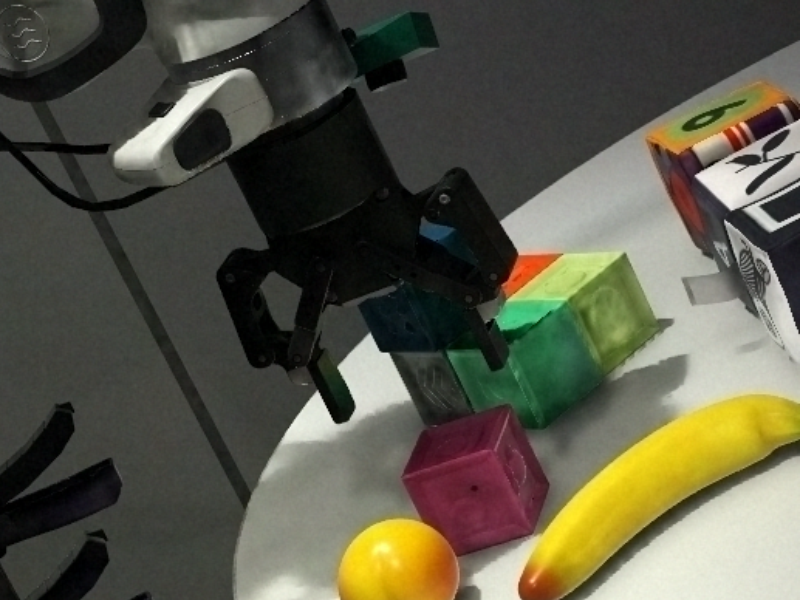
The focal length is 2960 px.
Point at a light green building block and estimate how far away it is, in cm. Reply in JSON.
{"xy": [605, 297], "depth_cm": 168.6}
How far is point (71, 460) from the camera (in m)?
2.639
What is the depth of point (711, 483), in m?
1.488
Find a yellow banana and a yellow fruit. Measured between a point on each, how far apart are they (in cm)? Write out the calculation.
Yellow banana: at (633, 492), depth ~ 146.4 cm
Yellow fruit: at (400, 571), depth ~ 146.9 cm
Gap across the image ~ 12.2 cm
Depth gap = 146.9 - 146.4 = 0.5 cm
Distance = sqrt(gap across the image**2 + depth gap**2) = sqrt(12.2**2 + 0.5**2) = 12.2 cm
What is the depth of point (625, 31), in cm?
260.8
